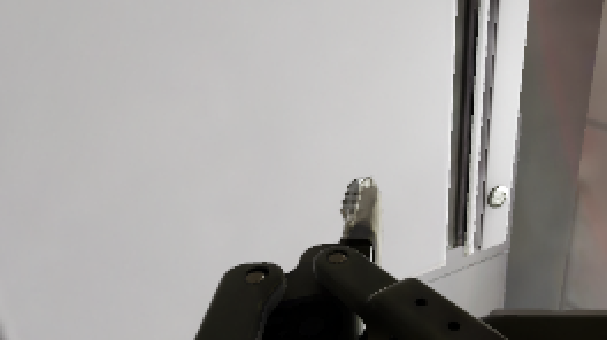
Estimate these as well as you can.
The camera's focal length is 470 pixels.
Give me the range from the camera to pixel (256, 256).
Pixel (256, 256) sits 29.5 centimetres from the camera.
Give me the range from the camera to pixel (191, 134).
Pixel (191, 134) sits 25.8 centimetres from the camera.
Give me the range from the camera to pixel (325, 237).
Pixel (325, 237) sits 30.8 centimetres from the camera.
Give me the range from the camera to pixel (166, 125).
Pixel (166, 125) sits 25.2 centimetres from the camera.
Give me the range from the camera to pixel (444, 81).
Pixel (444, 81) sits 29.9 centimetres from the camera.
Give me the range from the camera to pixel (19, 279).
Pixel (19, 279) sits 25.6 centimetres from the camera.
